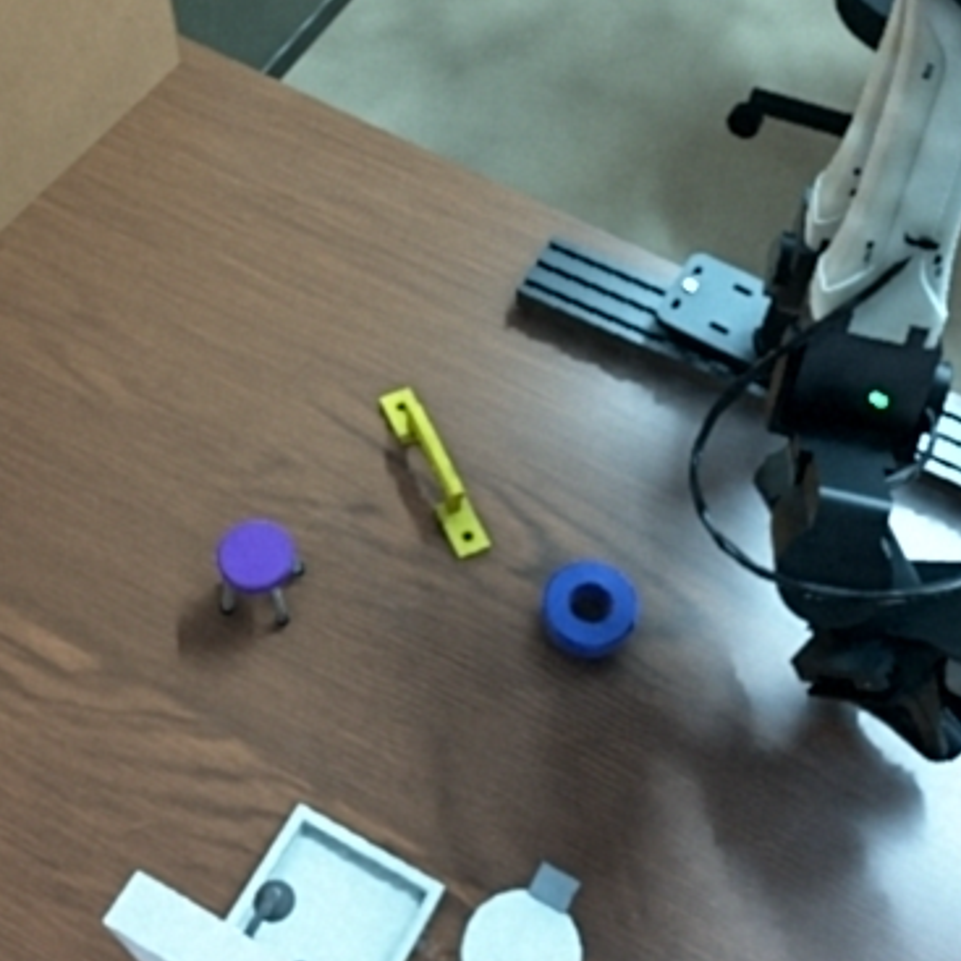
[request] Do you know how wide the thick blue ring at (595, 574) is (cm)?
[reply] Roughly 6.0 cm
